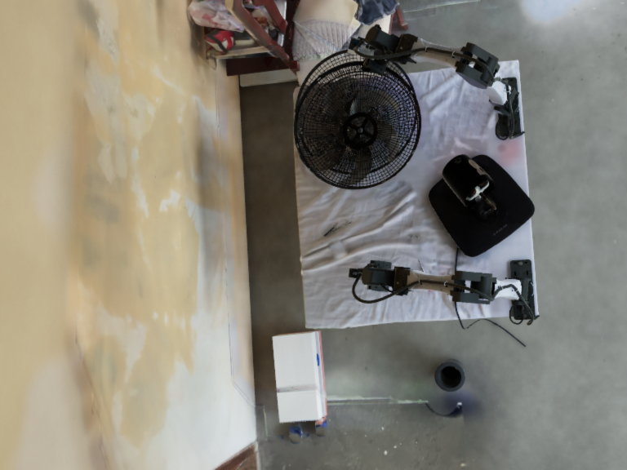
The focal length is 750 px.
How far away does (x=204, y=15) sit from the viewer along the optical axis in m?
2.988

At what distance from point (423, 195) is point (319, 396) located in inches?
46.24

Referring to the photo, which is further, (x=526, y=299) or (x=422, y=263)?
(x=422, y=263)

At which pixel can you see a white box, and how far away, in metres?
(293, 372), 3.305 metres

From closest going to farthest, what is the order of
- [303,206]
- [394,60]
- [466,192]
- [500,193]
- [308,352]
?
1. [466,192]
2. [394,60]
3. [500,193]
4. [303,206]
5. [308,352]

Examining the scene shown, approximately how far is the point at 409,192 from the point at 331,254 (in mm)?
352

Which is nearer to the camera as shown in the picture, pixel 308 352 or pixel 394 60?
pixel 394 60

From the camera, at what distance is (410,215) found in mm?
2609

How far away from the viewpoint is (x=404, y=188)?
8.587 ft

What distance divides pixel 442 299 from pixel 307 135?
72.9 cm

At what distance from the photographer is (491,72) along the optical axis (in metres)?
2.192

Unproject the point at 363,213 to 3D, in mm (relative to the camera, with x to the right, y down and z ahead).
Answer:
(177, -76, 2645)

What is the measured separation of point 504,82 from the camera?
2.287 metres

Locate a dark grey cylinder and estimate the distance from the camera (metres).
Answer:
[450, 374], 3.315 metres

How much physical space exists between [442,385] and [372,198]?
0.920 meters

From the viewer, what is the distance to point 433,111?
2606 mm

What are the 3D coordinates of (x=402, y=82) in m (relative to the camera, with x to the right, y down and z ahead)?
(0.293, -0.506, 2.477)

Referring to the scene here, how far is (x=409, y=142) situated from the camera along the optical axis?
2507 millimetres

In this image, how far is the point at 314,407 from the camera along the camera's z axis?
3276mm
